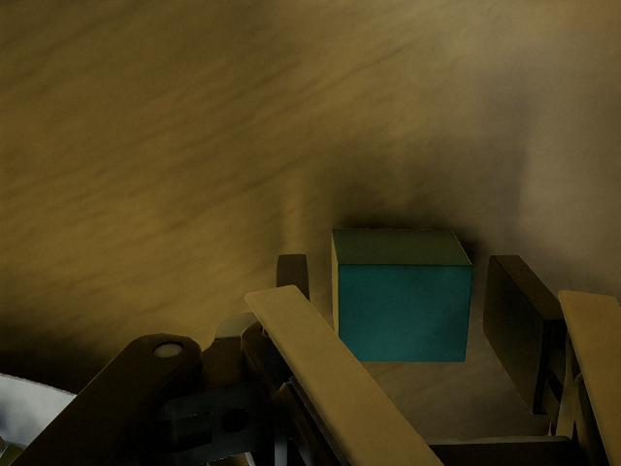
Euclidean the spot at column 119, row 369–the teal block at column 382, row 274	7 centimeters
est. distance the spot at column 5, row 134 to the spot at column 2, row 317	5 centimeters
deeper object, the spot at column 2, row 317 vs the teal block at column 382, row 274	the spot at column 2, row 317
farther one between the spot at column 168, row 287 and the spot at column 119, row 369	the spot at column 168, row 287
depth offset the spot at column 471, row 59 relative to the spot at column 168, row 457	5 centimeters
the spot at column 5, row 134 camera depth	17 centimeters
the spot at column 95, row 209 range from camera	18 centimeters
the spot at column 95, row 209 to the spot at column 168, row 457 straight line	8 centimeters
